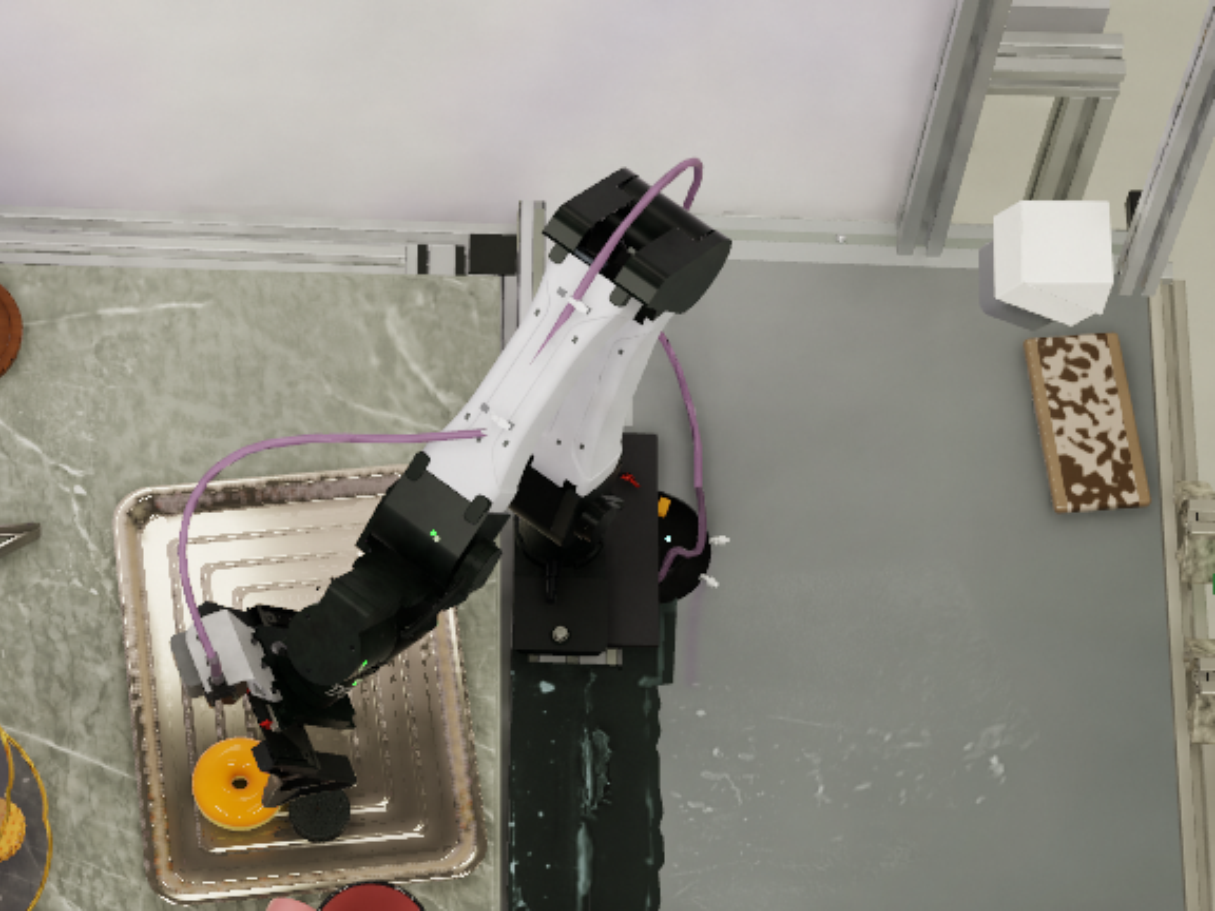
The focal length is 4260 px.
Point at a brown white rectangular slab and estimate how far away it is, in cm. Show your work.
Position in the image: (1095, 477)
Opposite edges: (1040, 431), (1134, 413)
Size in pixels = √((1134 − 1040)² + (431 − 413)²) = 96 px
True size ≈ 7.6 cm
Distance from the camera = focal length × true size ÷ size in pixels = 4260 × 7.6 ÷ 96 = 337.2 cm
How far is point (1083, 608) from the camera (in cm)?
324.6
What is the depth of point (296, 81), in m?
3.25
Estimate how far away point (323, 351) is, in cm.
332.6
